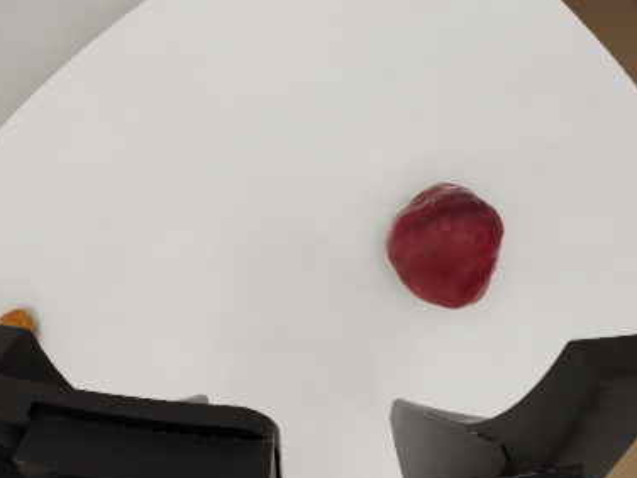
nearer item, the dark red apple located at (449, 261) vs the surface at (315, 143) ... the dark red apple located at (449, 261)
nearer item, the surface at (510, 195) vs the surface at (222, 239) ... the surface at (510, 195)
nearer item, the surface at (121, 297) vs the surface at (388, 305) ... the surface at (388, 305)
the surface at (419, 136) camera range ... 31.4 cm
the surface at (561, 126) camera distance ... 28.6 cm
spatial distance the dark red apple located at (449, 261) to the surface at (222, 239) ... 18.9 cm
